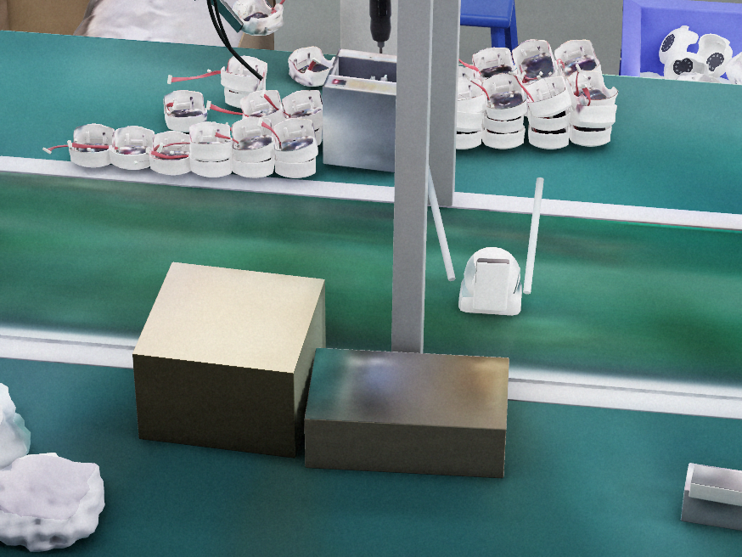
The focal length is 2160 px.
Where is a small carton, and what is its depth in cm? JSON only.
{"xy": [389, 391], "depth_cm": 292.3}
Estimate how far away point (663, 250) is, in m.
3.359
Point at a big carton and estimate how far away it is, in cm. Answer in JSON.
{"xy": [230, 376], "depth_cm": 287.2}
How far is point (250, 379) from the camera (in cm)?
286.8
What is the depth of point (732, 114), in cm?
369.5
